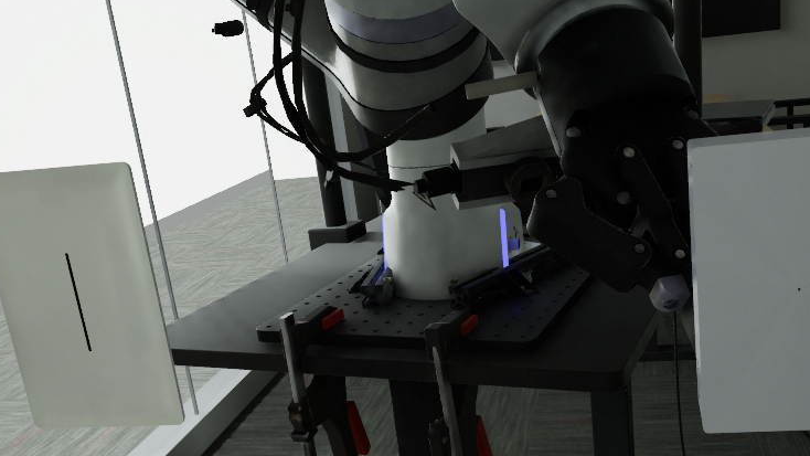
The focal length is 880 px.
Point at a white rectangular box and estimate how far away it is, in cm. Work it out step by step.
Location: (775, 241)
Endpoints: (797, 129), (807, 430)
Span in pixels = √((807 - 797)² + (430 - 129)²) = 301 px
Actual span ≈ 11.9 cm
Depth = focal length × actual span / span in pixels = 880 × 11.9 / 301 = 34.8 cm
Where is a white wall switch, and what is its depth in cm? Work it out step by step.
Location: (78, 247)
Endpoints: (48, 167), (105, 427)
Span in pixels = √((105 - 48)² + (427 - 167)²) = 266 px
Actual span ≈ 12.0 cm
Depth = focal length × actual span / span in pixels = 880 × 12.0 / 266 = 39.7 cm
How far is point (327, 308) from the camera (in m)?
0.895
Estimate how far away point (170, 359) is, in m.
0.390
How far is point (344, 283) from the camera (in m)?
1.049
